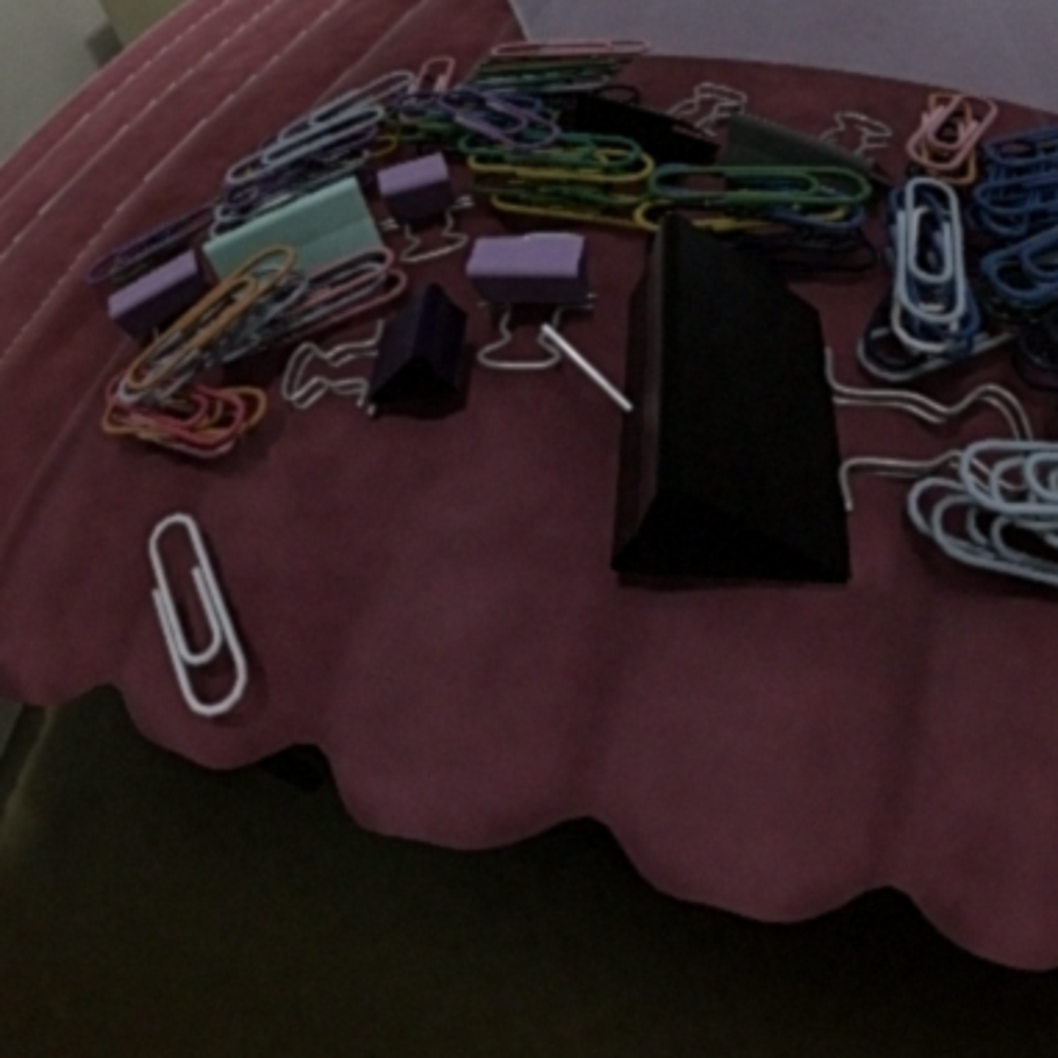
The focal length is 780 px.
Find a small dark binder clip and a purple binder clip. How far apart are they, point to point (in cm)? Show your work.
Small dark binder clip: pixel (431, 342), depth ≈ 8.9 cm
Purple binder clip: pixel (540, 265), depth ≈ 8.9 cm
Gap across the image ≈ 1.7 cm
Depth gap = 8.9 − 8.9 = 0.0 cm
Straight-line distance = √(gap across the image² + depth gap²) = √(1.7² + 0.0²) = 1.7 cm
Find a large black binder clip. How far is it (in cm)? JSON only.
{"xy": [765, 442], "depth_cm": 7.1}
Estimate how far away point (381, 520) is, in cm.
9.3
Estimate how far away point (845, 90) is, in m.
0.112
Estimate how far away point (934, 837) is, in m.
0.061
